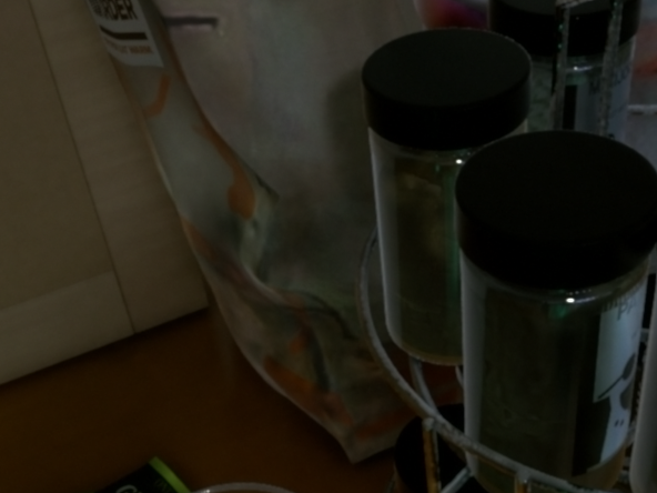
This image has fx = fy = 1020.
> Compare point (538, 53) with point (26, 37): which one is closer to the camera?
It looks like point (538, 53) is nearer.
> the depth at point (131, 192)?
Looks like 51.4 centimeters.
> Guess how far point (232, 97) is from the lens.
Maybe 35.6 centimeters.
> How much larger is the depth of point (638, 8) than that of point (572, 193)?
The gap is 7.5 centimeters.
